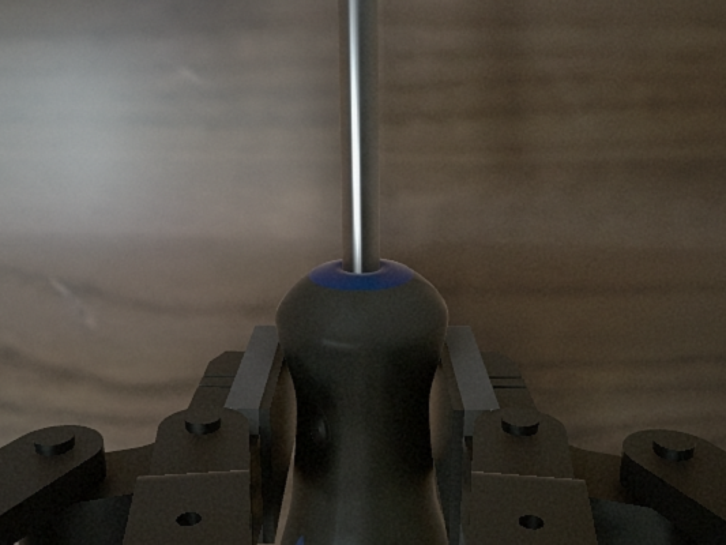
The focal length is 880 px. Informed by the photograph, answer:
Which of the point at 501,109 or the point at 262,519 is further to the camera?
the point at 501,109

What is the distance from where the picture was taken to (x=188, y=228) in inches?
6.93

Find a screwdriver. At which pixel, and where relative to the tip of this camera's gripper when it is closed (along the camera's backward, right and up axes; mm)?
(380, 348), offset (25, 3, 10)

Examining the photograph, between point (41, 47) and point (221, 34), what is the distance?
0.112ft

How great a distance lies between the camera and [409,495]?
144 millimetres

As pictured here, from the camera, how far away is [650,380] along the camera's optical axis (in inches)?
7.30

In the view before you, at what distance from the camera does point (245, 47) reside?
0.539 feet

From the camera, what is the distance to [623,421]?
0.619 ft

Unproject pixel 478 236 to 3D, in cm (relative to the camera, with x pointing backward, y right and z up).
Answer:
(-17.6, 2.3, 0.7)

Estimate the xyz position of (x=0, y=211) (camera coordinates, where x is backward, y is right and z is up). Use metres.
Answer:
(-0.175, -0.073, 0.012)

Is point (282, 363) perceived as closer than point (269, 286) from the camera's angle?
Yes

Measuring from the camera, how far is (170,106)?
16.8cm

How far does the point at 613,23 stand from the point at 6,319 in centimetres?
13.4

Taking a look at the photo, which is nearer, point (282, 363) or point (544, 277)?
point (282, 363)

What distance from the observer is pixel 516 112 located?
6.60 inches

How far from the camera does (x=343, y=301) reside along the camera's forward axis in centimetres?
13.3

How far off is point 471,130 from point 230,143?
46 millimetres

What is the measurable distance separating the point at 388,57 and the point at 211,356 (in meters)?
0.07
